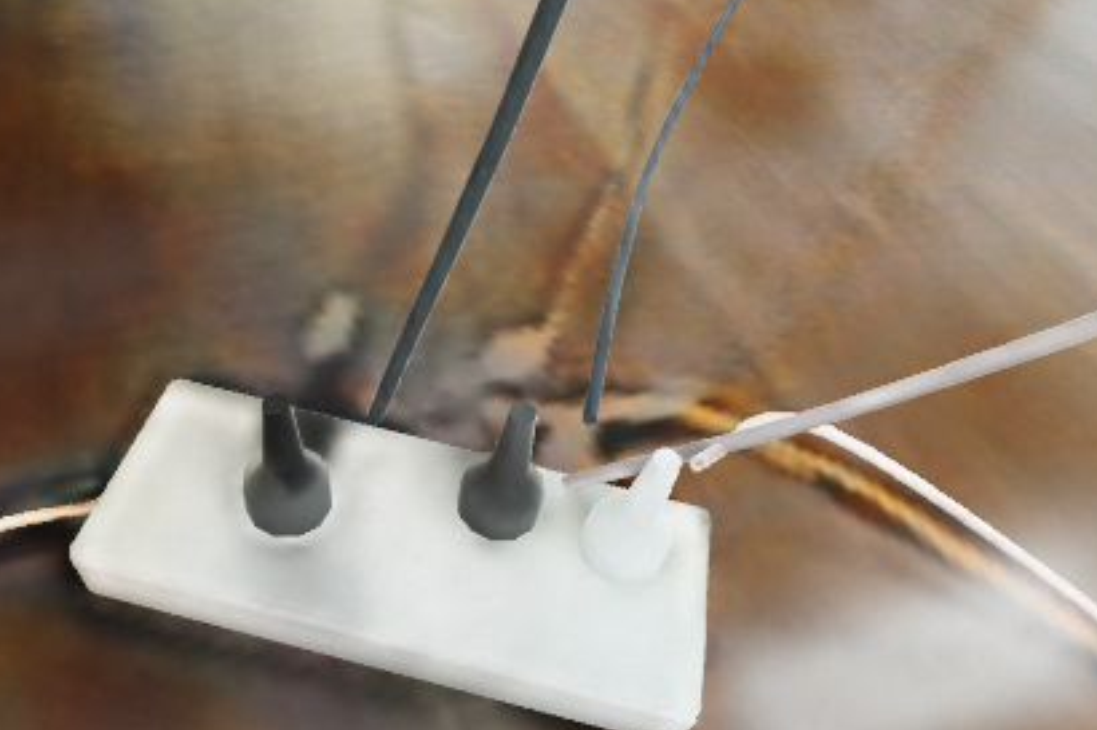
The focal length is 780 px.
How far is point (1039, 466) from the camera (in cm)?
41.6
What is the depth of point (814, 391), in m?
0.432
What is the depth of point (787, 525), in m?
0.378
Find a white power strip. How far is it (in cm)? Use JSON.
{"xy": [603, 581], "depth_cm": 31.1}
